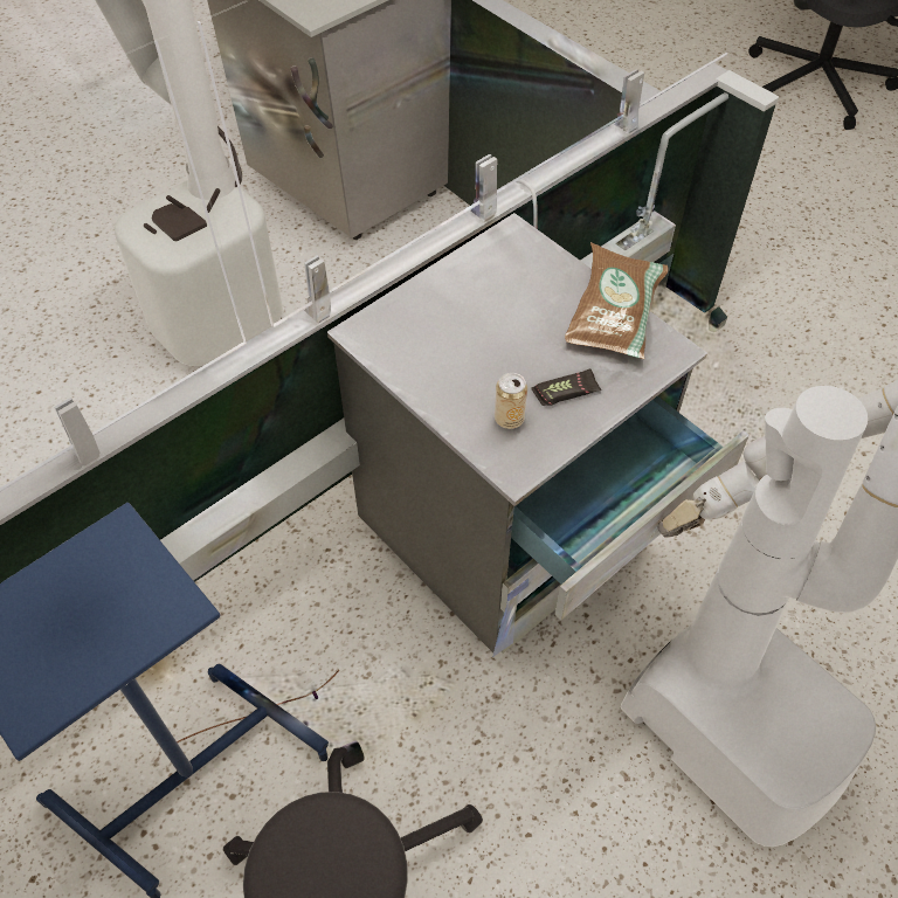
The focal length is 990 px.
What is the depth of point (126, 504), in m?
1.909
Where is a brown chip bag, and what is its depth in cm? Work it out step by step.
Pixel: (606, 301)
Opposite edges: (583, 293), (649, 312)
Size in pixels = √((649 - 583)² + (312 - 293)²) = 69 px
Actual size ≈ 15.8 cm
Depth = focal length × actual size / size in pixels = 990 × 15.8 / 69 = 226.7 cm
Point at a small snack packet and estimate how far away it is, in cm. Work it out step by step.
Pixel: (560, 387)
Opposite edges: (536, 396), (595, 379)
Size in pixels = √((595 - 536)² + (396 - 379)²) = 61 px
Actual size ≈ 13.9 cm
Depth = focal length × actual size / size in pixels = 990 × 13.9 / 61 = 225.6 cm
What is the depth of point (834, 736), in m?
2.292
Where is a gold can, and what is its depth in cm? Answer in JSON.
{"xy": [513, 413], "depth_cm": 205.8}
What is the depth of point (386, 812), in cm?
246.4
